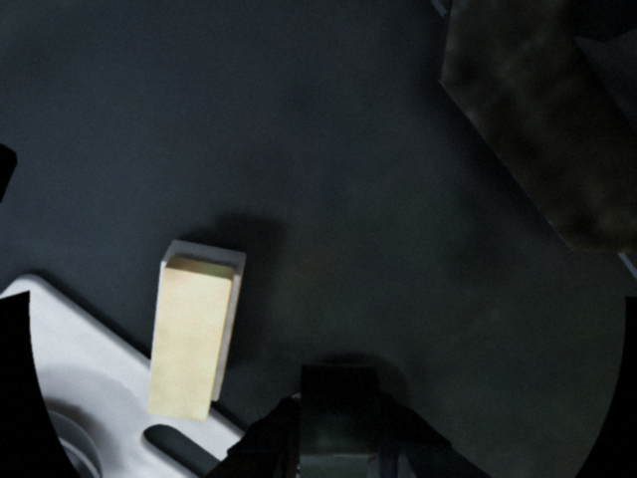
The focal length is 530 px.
required lateral move for the yellow block at (195,362)	Left.
approach-axis distance from the fingertips to the yellow block at (195,362)	63 millimeters.
